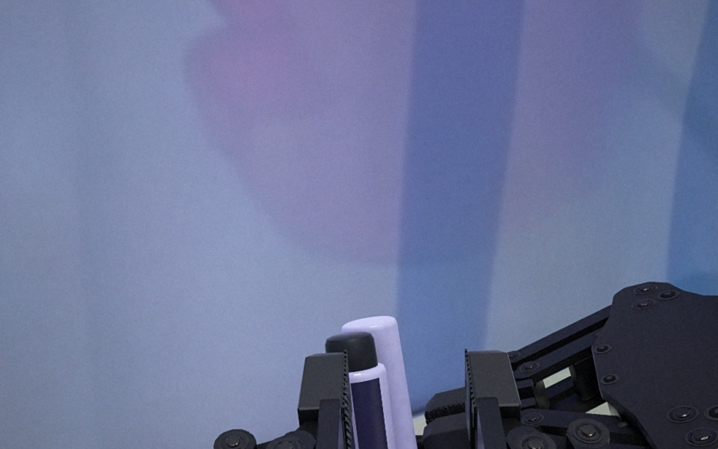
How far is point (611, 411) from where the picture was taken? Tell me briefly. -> Approximately 20.4 centimetres.
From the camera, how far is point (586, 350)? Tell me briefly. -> 23.2 centimetres.
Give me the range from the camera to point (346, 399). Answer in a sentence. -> It's 16.6 centimetres away.
